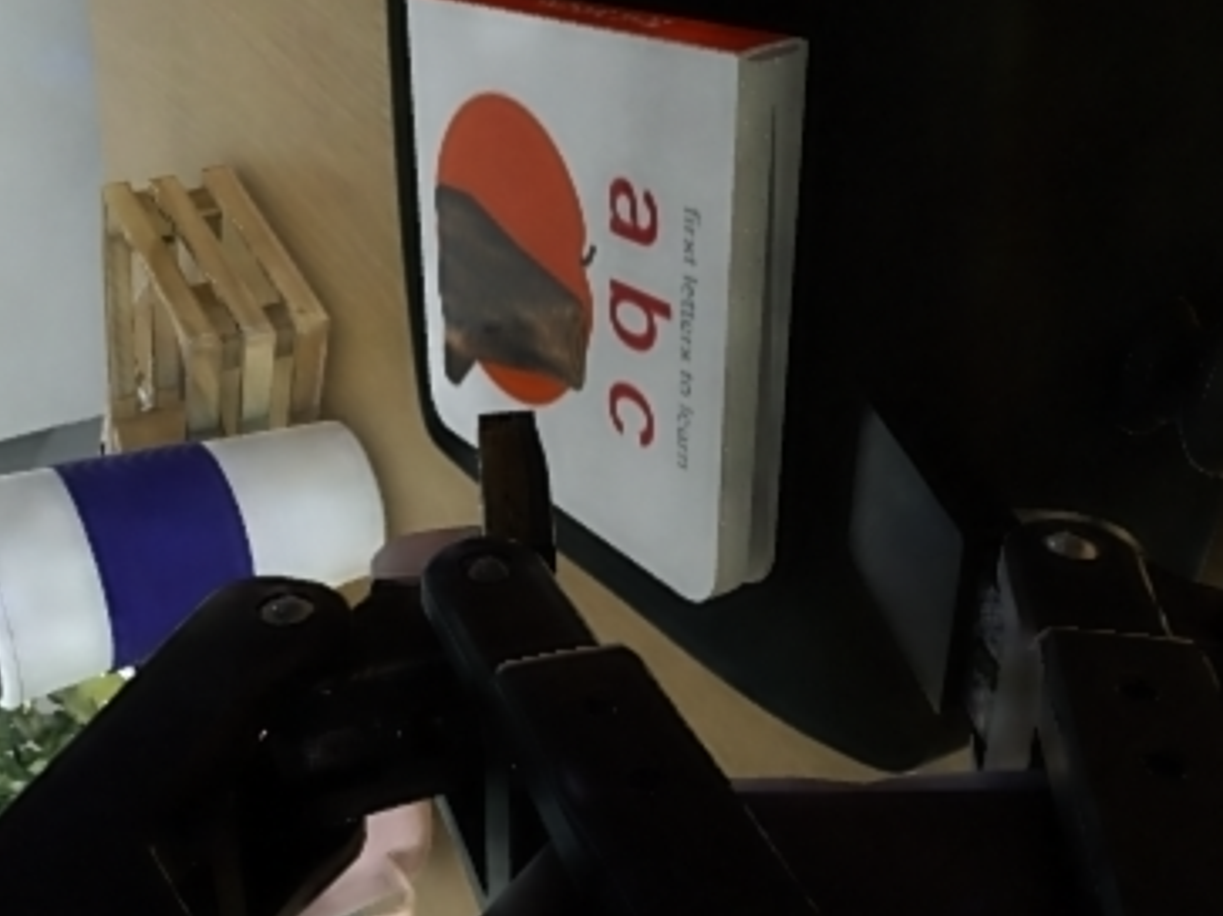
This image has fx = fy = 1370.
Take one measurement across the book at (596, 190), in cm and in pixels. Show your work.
Actual size ≈ 9.1 cm
Edges: (575, 518), (609, 7)
Apparent size = √((609 - 575)² + (518 - 7)²) = 512 px
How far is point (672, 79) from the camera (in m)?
0.20
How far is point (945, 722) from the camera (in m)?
0.21
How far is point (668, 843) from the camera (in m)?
0.09
